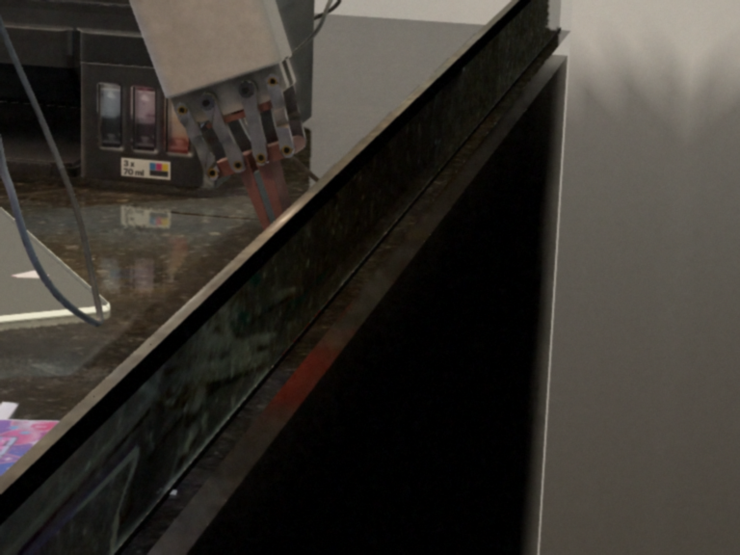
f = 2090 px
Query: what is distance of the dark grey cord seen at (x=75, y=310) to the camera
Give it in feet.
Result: ~4 ft
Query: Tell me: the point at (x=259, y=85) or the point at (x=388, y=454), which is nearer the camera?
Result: the point at (x=259, y=85)
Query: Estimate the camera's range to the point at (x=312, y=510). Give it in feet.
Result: ~5 ft
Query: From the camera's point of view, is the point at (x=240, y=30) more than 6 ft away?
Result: no
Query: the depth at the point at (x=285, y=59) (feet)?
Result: ~4 ft
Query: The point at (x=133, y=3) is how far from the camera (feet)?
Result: ~4 ft
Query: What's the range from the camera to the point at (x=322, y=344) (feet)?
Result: ~5 ft
